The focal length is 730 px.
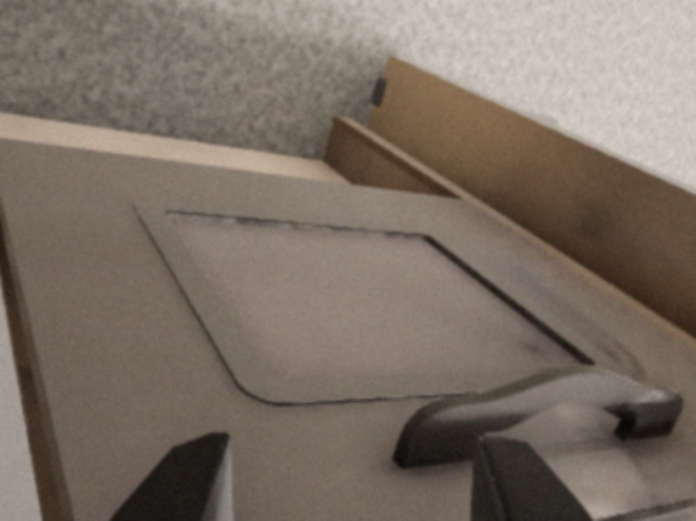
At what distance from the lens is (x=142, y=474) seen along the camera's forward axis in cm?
19.4

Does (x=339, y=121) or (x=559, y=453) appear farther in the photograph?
(x=339, y=121)

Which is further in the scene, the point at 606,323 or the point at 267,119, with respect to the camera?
the point at 267,119

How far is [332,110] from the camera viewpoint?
764mm

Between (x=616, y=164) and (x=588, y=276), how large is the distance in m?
0.08

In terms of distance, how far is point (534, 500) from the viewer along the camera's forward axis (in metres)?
0.13

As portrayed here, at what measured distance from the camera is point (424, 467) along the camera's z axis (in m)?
0.23

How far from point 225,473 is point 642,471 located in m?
0.18

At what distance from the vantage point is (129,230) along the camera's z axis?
1.104ft

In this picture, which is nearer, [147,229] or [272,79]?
[147,229]

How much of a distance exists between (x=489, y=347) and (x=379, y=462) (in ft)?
0.41

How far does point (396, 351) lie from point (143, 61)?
0.46 m

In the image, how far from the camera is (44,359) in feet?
0.75

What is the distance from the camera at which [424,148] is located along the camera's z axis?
2.268ft

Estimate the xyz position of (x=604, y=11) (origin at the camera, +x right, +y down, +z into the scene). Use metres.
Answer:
(0.314, -0.305, 0.874)

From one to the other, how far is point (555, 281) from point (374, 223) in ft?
0.39

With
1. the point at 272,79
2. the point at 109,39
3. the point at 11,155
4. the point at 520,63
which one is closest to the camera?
the point at 11,155

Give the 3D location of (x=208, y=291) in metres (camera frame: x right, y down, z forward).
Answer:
(-0.057, 0.013, 0.299)

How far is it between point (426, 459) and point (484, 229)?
0.31 meters

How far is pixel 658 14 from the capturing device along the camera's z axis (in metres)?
0.92

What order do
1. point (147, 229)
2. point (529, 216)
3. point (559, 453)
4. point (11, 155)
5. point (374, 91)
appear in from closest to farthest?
point (559, 453) < point (147, 229) < point (11, 155) < point (529, 216) < point (374, 91)

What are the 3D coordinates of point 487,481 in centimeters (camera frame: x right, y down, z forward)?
(2.6, 4.2, 13.7)

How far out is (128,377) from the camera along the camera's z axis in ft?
0.76
